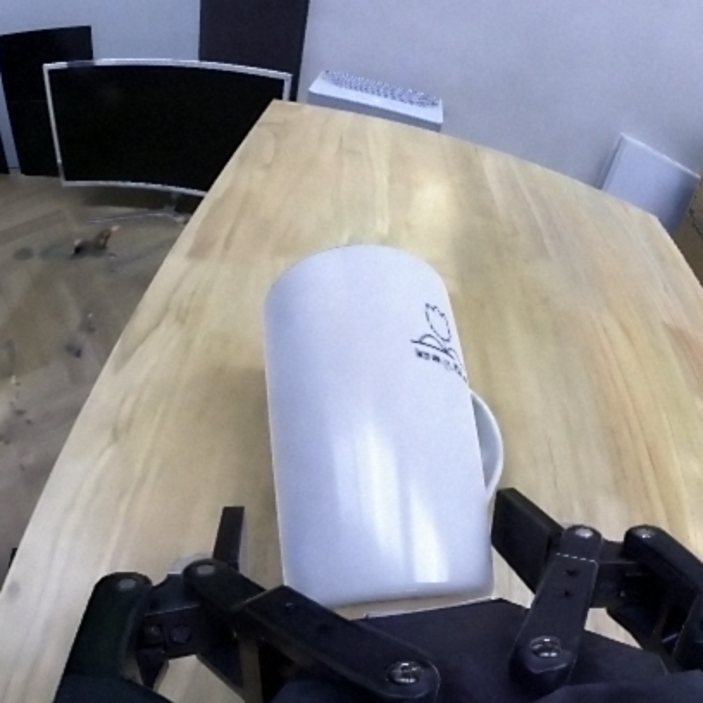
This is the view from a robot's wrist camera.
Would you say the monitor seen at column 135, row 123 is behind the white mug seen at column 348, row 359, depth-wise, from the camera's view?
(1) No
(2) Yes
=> 2
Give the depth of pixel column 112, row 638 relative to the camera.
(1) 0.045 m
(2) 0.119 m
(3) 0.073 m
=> 3
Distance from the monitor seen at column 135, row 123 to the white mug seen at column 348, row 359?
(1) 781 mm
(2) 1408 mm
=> 2
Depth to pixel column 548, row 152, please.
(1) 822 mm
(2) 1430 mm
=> 2
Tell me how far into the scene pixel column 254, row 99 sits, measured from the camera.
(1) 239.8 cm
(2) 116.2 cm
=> 2
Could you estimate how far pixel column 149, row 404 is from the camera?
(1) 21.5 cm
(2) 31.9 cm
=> 1
